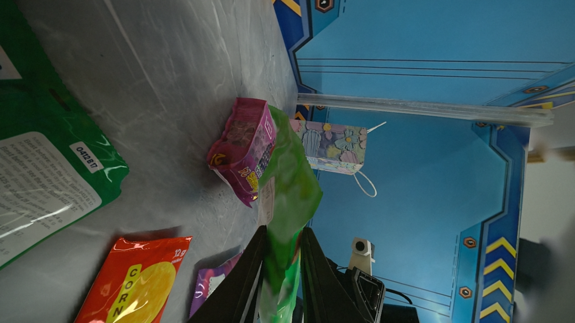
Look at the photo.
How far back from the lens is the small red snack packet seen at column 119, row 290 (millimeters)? About 140 millimeters.
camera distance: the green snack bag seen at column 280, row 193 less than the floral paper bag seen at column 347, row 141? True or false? True.
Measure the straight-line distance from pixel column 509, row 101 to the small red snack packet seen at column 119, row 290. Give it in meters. About 1.130 meters.
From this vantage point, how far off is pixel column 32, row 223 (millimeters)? About 85 millimeters.
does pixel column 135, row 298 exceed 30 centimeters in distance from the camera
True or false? False.
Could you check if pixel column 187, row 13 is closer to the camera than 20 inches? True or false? True.
